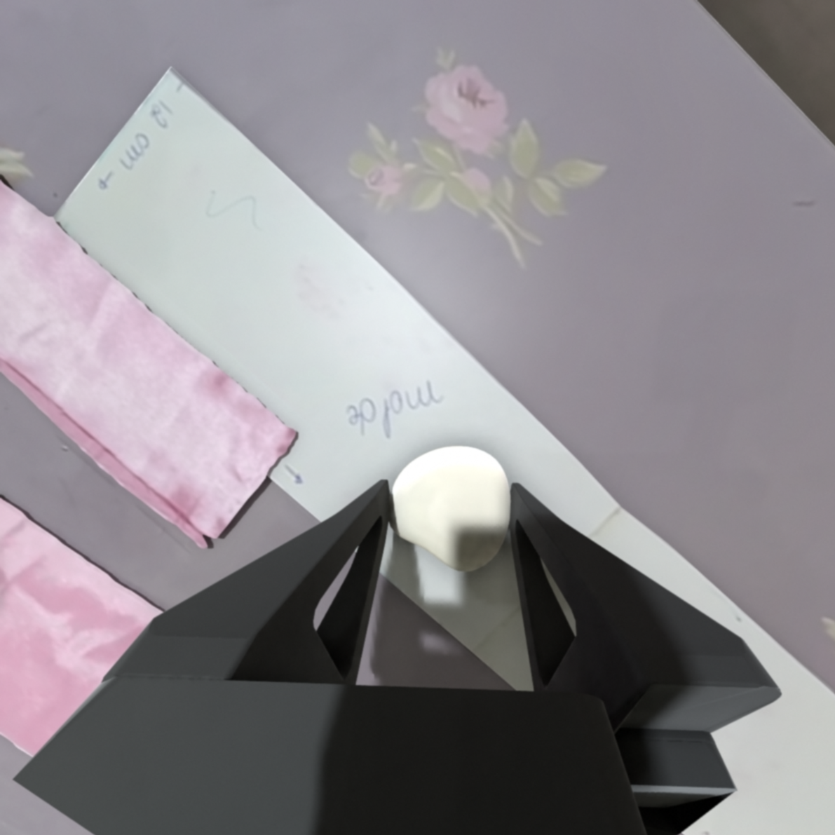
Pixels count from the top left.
> Estimate how far from the lens the folded pale pink satin strip seen at (129, 362) is.
[A] 129 mm
[B] 225 mm
A
> Lateral offset direction of the folded pale pink satin strip seen at (129, 362) relative to the TCP: left or right?
[A] left
[B] right
A
